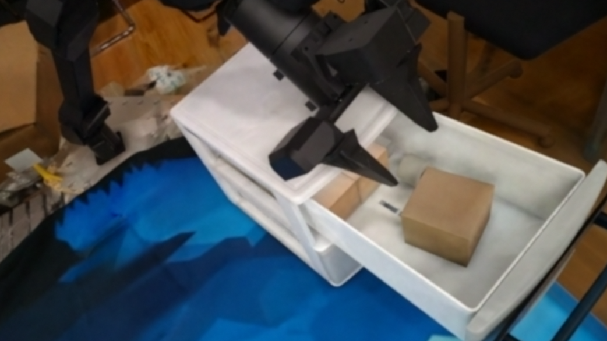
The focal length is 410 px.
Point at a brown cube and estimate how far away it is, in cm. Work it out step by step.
Location: (443, 225)
Edge pixels: (430, 253), (461, 175)
Apparent size = √((461 - 430)² + (253 - 175)²) = 84 px
Actual size ≈ 7.9 cm
Distance = focal length · actual size / apparent size = 410 · 7.9 / 84 = 38.6 cm
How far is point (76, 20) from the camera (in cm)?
49.6
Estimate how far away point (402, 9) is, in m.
0.295
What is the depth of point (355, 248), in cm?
39.0
